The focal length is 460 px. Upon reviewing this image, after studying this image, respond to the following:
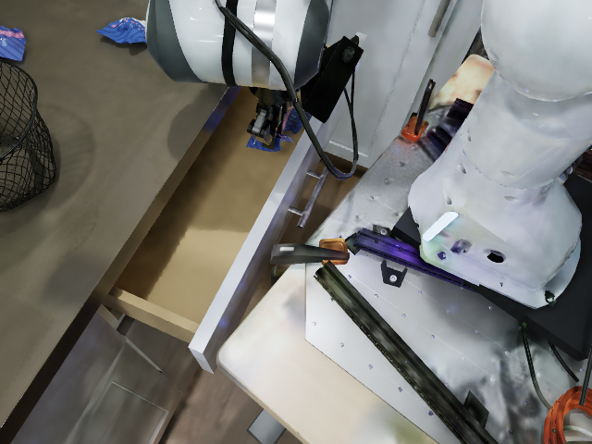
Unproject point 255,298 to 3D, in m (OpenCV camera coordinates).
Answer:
(-0.129, 0.244, 1.474)

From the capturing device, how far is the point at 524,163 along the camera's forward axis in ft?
1.39

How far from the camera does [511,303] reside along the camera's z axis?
54.7 centimetres

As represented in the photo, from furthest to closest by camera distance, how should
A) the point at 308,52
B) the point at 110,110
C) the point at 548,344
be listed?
1. the point at 110,110
2. the point at 548,344
3. the point at 308,52

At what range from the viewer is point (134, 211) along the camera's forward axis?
569mm

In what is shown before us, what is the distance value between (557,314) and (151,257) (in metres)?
0.57

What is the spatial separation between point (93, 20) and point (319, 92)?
39.7cm

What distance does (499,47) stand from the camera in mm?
290

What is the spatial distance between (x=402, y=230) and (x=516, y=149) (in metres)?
0.19

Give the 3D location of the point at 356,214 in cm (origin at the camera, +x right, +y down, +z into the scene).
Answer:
(8.4, -1.1, 64.0)

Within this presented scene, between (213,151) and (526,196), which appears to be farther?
(213,151)

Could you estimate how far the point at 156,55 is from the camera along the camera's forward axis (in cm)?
45.5

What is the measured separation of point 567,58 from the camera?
26.3 cm

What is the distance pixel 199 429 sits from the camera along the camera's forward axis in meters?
1.29

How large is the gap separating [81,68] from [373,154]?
1.02 metres

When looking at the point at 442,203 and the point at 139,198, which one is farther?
the point at 139,198

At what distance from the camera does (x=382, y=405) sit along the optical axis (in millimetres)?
533
